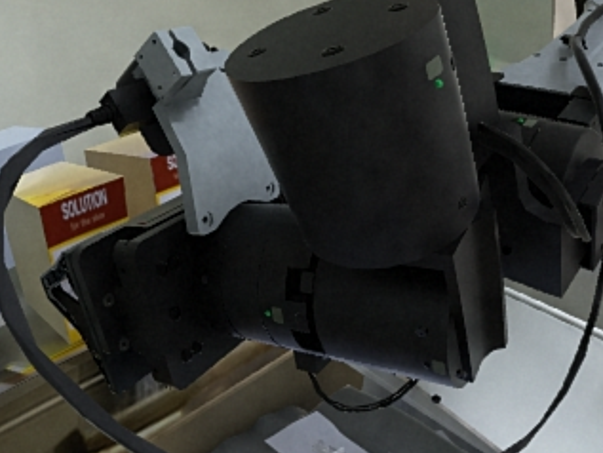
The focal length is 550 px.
Determine the additional camera distance of the surface at (139, 181) over the surface at (280, 98). Answer in centimeters.
roughly 23 centimetres
Determine the additional camera distance of the surface at (84, 198) over the surface at (533, 94). Answer in centimeters.
roughly 6 centimetres
Determine the additional camera distance of the surface at (484, 448) over the surface at (491, 324). Answer in centimeters.
roughly 5 centimetres
